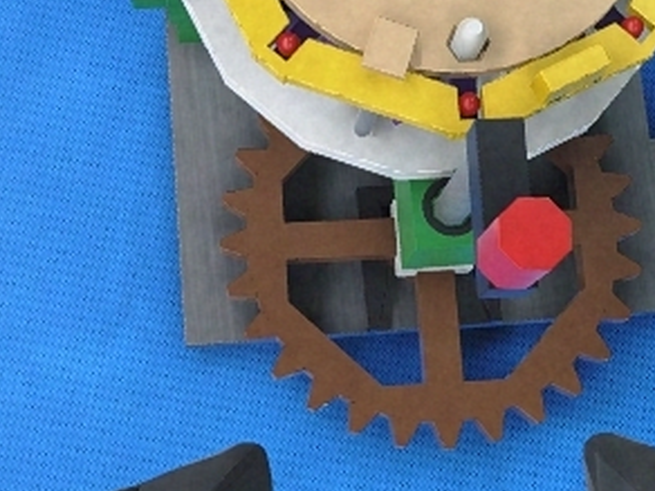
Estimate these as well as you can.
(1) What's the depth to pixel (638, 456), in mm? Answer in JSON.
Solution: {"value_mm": 149}
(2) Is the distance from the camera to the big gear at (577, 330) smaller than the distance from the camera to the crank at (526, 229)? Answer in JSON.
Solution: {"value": false}
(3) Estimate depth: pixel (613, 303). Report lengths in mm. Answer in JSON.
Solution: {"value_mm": 428}
